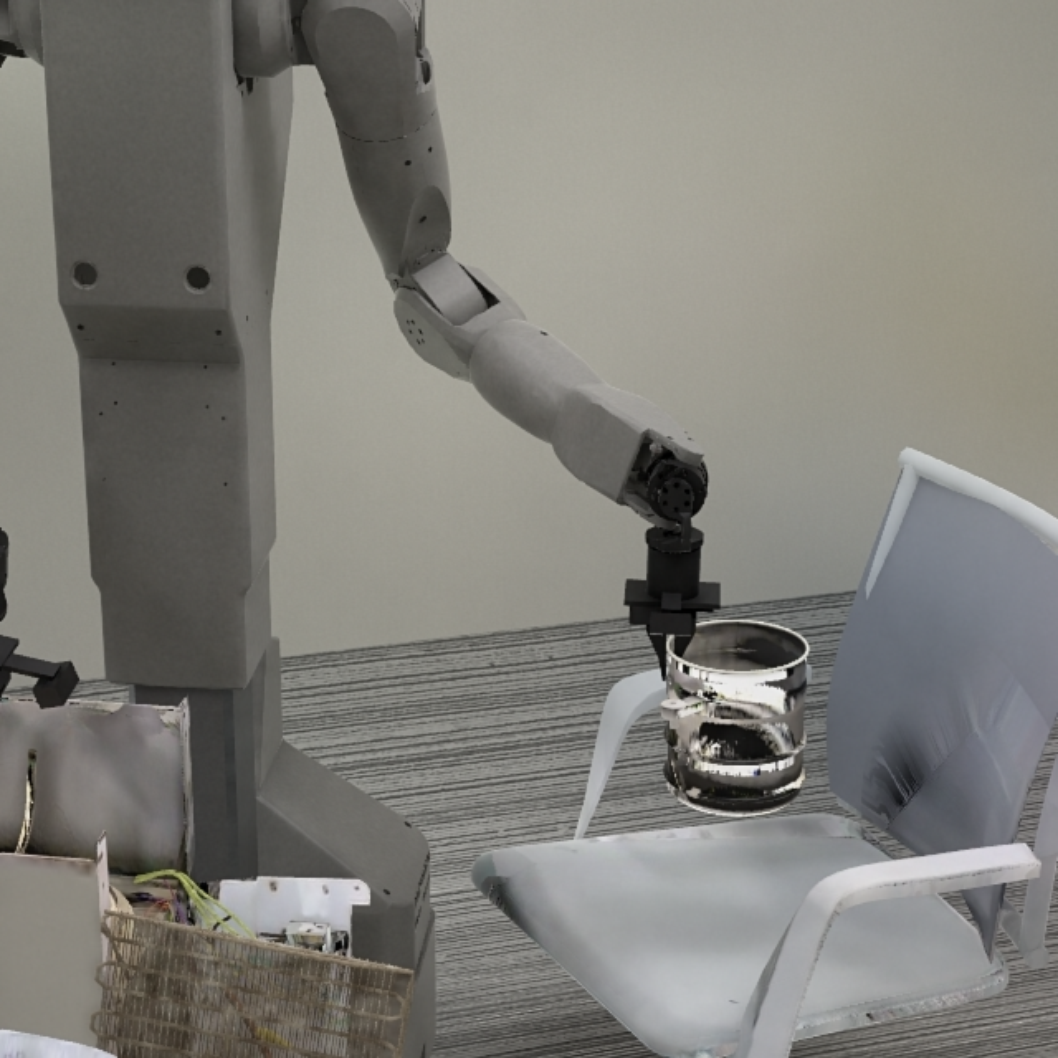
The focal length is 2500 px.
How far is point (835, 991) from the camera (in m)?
2.71
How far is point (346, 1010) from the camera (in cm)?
216.0
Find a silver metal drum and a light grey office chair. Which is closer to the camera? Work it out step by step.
Silver metal drum: pixel (746, 748), depth ≈ 265.1 cm
Light grey office chair: pixel (946, 655), depth ≈ 294.1 cm
Compare the depths: 265.1 < 294.1
Answer: silver metal drum
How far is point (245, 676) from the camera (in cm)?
283.5
